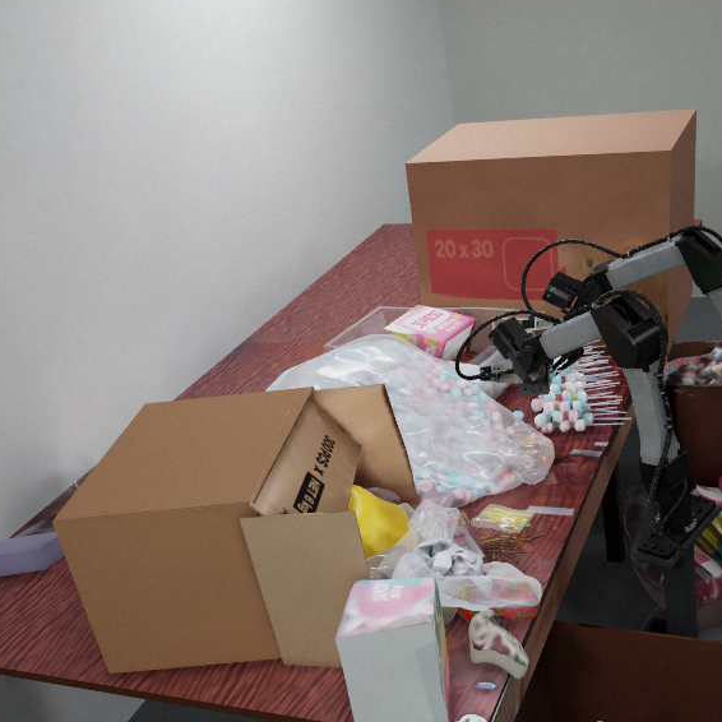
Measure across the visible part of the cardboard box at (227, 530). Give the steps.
Physical size: about 49.9 cm
Opposite edges: (57, 537), (358, 525)
Size in pixels = sqrt((358 - 57)^2 + (537 - 525)^2) = 301 px
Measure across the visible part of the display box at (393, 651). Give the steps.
Physical size: about 16.0 cm
Opposite edges: (339, 654), (446, 649)
Size in pixels = sqrt((446 - 339)^2 + (654 - 649)^2) = 107 px
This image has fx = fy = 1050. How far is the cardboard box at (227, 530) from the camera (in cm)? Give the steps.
Distance from the camera = focal length * physical size / size in pixels = 1050 * 49.9 / 301 = 174.1 cm
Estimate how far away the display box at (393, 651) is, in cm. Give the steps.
Distance from the camera = focal length * physical size / size in pixels = 1050 * 16.0 / 107 = 157.0 cm
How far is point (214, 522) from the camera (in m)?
1.676
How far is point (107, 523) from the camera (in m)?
1.681
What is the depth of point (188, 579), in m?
1.727
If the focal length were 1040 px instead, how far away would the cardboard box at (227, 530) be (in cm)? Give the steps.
Distance from the camera = focal length * physical size / size in pixels = 1040 * 49.9 / 301 = 172.4 cm
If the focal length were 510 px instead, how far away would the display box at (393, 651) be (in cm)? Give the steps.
Distance from the camera = focal length * physical size / size in pixels = 510 * 16.0 / 107 = 76.3 cm
